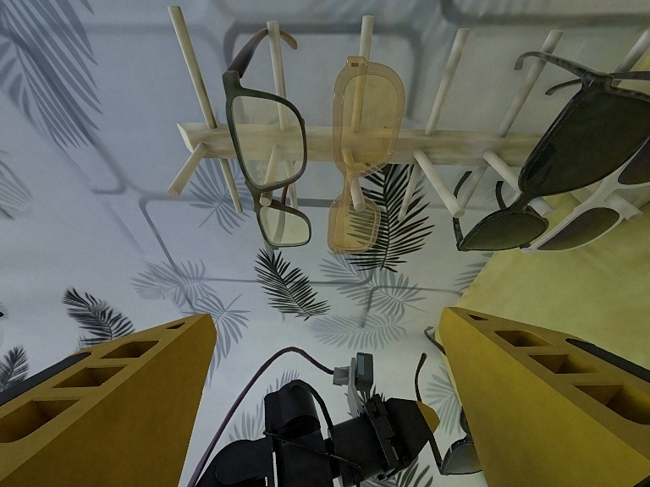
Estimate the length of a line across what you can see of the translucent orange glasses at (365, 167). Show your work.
Real size: about 13.2 cm
Edge pixels: (362, 251), (370, 61)
Size in pixels = sqrt((370 - 362)^2 + (251 - 61)^2) = 190 px
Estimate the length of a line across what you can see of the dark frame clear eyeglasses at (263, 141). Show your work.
Real size: about 4.1 cm
Edge pixels: (235, 150), (305, 130)
Size in pixels = sqrt((305 - 235)^2 + (150 - 130)^2) = 73 px
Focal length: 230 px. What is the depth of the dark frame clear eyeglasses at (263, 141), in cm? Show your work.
Distance from the camera = focal length * real size / size in pixels = 230 * 4.1 / 73 = 12.9 cm
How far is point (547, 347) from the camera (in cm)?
6.0
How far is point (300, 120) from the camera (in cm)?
11.7
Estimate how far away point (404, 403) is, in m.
0.29
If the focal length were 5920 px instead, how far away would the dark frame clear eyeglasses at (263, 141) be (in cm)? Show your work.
Distance from the camera = focal length * real size / size in pixels = 5920 * 4.1 / 73 = 332.5 cm
